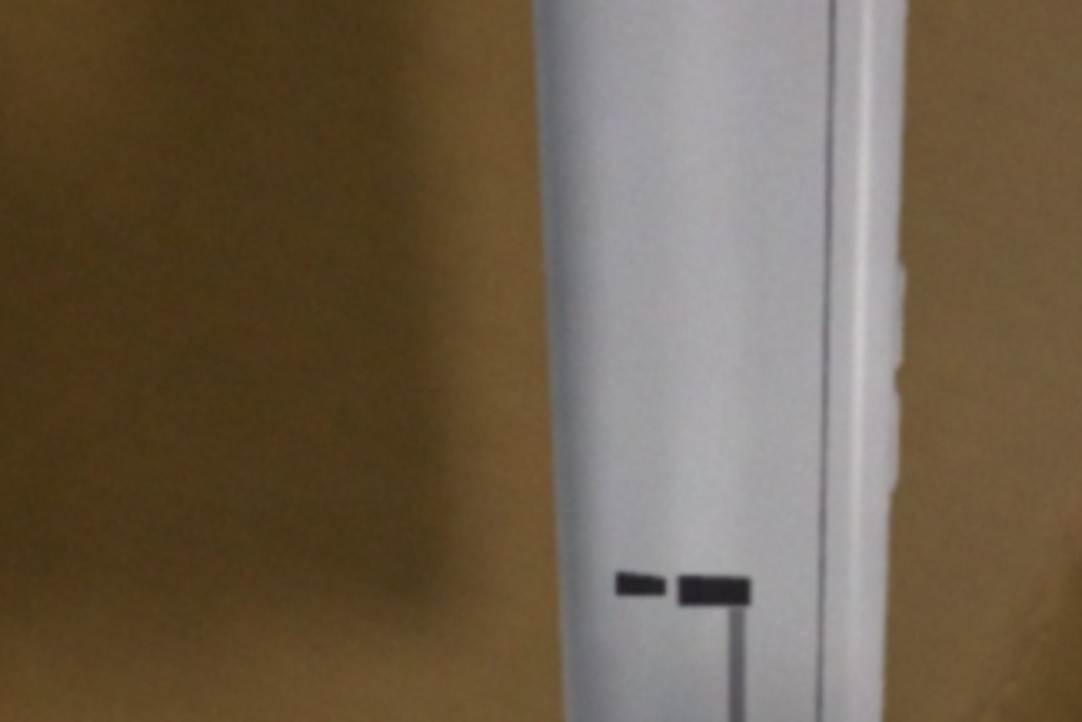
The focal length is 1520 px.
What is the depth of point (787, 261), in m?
0.064
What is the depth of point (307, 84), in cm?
17.7
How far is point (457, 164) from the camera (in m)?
0.179
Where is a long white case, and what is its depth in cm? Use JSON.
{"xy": [670, 314], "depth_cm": 6.5}
